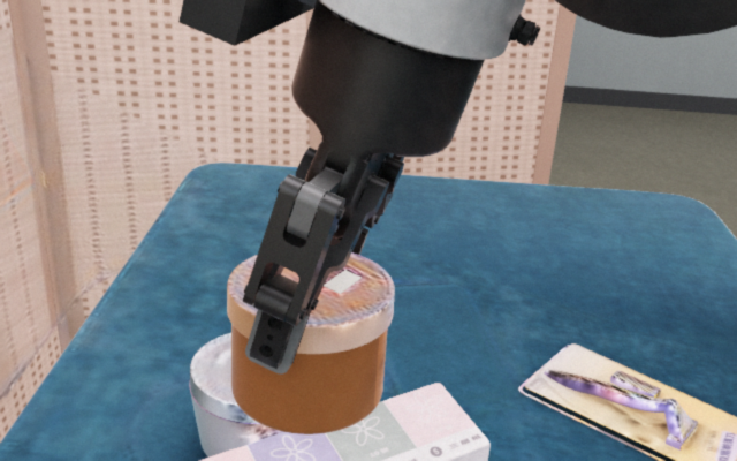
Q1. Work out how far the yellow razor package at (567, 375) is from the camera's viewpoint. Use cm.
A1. 71.3 centimetres

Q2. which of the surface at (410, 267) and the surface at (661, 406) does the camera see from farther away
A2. The surface at (410, 267)

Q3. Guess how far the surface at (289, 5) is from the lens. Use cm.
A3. 37.3 centimetres

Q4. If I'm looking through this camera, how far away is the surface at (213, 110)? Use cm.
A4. 140.4 centimetres

